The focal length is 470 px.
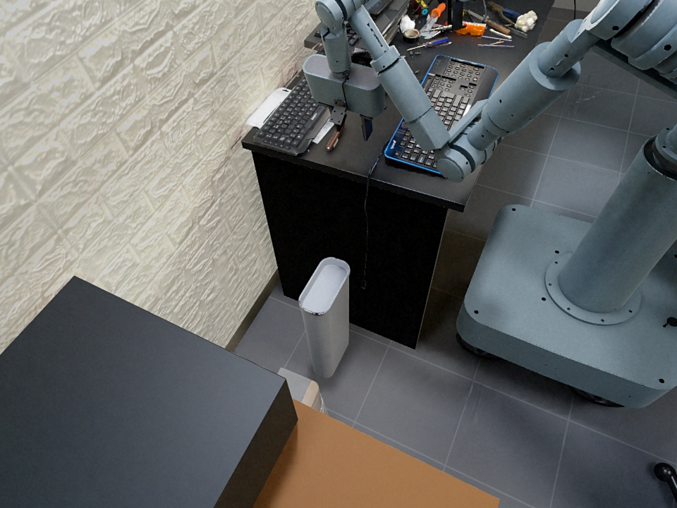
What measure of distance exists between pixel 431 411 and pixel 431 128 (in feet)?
3.467

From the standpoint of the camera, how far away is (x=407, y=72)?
0.803 m

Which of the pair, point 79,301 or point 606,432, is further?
point 606,432

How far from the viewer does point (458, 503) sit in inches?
27.28

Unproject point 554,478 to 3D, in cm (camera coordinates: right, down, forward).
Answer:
(63.5, 66.4, 146.8)

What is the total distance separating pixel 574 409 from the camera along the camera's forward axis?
1589mm

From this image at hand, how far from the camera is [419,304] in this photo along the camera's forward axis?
1479 millimetres

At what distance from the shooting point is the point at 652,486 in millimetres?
1455

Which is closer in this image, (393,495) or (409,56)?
(393,495)

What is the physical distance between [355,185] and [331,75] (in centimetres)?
35.5

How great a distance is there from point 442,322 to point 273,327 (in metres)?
0.626

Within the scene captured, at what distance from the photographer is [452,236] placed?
2021 millimetres

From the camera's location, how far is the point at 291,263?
1.643 metres

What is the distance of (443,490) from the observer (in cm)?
70.3

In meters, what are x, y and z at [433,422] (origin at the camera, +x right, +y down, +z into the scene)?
(0.302, 0.545, 1.568)

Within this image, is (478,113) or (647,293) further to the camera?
(647,293)

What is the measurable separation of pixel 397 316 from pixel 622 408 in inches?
29.78
